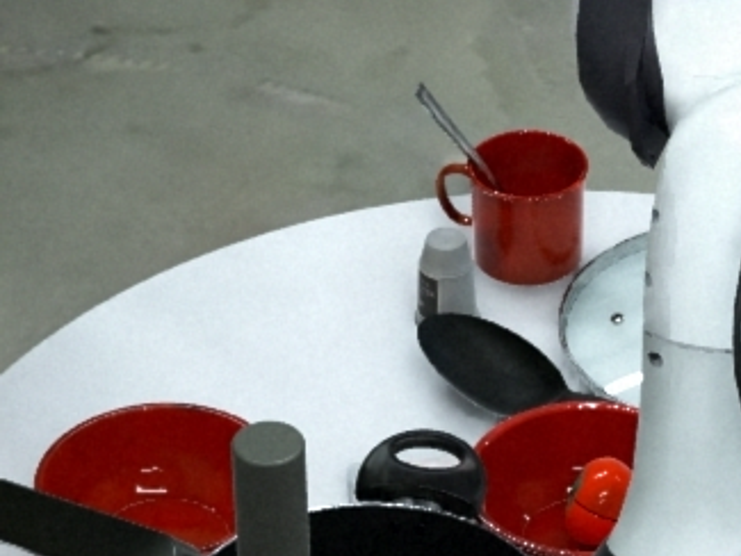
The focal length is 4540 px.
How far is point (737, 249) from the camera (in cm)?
203.3
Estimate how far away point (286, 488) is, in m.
1.66
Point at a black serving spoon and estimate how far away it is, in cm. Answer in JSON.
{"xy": [473, 361], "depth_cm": 313.0}
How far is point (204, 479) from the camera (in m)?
3.03
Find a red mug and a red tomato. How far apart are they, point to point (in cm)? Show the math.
Red mug: at (548, 208), depth ≈ 318.5 cm
Red tomato: at (600, 527), depth ≈ 294.6 cm
Offset in the image plane ≈ 22.2 cm
Depth offset = 318.5 - 294.6 = 23.9 cm
Distance = √(offset in the image plane² + depth offset²) = √(22.2² + 23.9²) = 32.6 cm
